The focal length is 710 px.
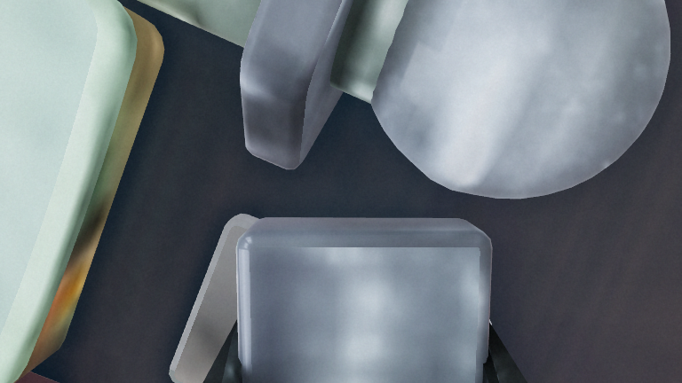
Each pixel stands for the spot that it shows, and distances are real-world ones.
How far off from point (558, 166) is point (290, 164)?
0.050m

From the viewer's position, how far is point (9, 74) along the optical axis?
0.125 meters

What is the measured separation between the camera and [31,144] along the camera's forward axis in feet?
0.413

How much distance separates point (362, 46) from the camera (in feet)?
0.399

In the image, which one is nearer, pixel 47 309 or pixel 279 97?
pixel 279 97

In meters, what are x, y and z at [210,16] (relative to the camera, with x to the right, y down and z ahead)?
(-0.024, -0.032, 0.129)

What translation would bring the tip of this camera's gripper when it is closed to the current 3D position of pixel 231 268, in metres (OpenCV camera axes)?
(-0.028, -0.008, 0.021)

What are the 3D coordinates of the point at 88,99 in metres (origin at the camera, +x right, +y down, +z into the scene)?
(-0.045, -0.016, 0.125)

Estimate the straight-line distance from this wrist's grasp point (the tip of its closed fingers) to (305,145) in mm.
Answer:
36

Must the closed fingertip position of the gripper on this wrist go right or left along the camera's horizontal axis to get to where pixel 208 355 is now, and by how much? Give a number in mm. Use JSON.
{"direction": "left", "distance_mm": 33}

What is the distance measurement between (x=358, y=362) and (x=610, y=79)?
0.061 metres

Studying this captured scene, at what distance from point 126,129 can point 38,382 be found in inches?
2.46

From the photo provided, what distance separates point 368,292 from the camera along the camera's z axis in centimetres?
11.7

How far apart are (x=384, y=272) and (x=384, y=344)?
12 mm

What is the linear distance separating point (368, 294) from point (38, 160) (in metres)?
0.063

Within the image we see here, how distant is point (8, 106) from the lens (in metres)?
0.125

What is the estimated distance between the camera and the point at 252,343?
11.8 centimetres

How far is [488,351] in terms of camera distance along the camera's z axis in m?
0.123

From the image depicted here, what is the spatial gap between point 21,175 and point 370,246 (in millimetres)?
64

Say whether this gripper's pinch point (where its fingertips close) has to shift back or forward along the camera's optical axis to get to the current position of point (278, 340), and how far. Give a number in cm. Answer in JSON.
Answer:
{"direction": "back", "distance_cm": 1.8}

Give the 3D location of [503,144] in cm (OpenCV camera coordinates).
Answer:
(2.6, -0.8, 11.5)

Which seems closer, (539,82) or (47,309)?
(539,82)

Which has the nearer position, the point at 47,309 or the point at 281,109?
the point at 281,109

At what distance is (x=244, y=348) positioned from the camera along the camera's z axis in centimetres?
11.8

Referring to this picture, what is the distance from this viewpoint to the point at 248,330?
0.117m
